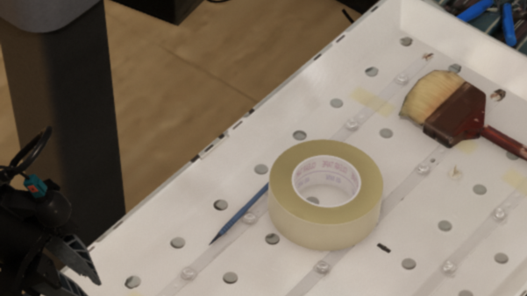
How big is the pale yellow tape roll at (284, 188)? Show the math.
Real size ≈ 13.1 cm
Edge pixels: (268, 189), (381, 201)
Size in pixels = √((381 - 268)² + (201 - 189)²) = 114 px
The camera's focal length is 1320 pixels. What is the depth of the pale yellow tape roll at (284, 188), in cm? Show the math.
Depth = focal length × real size / size in pixels = 1320 × 13.1 / 114 = 151.7 cm
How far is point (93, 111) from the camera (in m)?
1.91
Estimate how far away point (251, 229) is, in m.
1.55
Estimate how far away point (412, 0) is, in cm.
179.0
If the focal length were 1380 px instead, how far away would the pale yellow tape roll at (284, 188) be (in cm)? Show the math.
Depth = focal length × real size / size in pixels = 1380 × 13.1 / 114 = 158.6 cm
